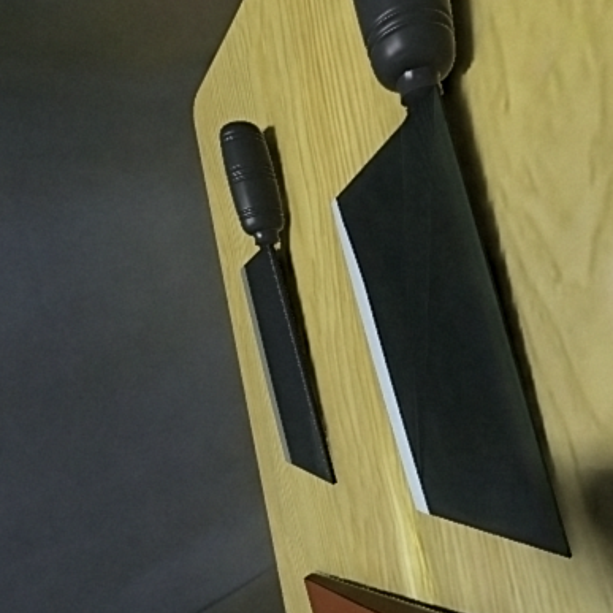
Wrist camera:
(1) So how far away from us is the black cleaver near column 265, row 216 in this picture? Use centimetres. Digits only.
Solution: 30.2
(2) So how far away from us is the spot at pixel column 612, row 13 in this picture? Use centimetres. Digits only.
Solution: 10.4
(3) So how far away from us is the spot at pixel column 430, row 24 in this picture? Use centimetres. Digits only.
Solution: 14.2
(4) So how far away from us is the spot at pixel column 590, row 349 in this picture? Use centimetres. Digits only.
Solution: 12.2
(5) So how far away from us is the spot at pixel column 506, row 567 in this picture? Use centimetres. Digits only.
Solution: 16.8
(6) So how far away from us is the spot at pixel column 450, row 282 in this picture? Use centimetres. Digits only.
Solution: 16.3
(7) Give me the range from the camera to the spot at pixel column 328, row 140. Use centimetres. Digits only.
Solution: 25.3
